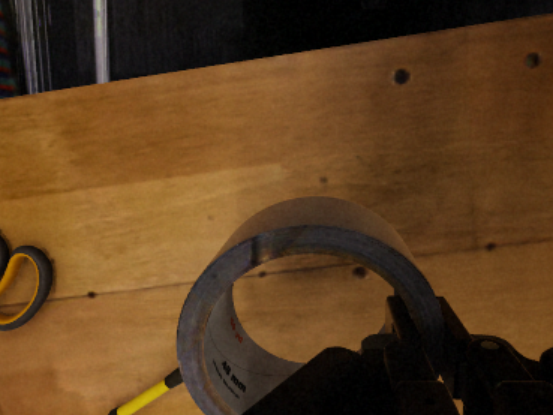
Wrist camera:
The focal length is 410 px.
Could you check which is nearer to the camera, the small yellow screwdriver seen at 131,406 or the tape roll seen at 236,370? tape roll
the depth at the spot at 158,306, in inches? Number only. 11.8
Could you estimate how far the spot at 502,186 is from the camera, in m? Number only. 0.259
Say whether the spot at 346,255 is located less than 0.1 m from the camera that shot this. no
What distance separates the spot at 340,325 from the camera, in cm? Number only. 28.7
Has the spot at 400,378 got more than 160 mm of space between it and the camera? no
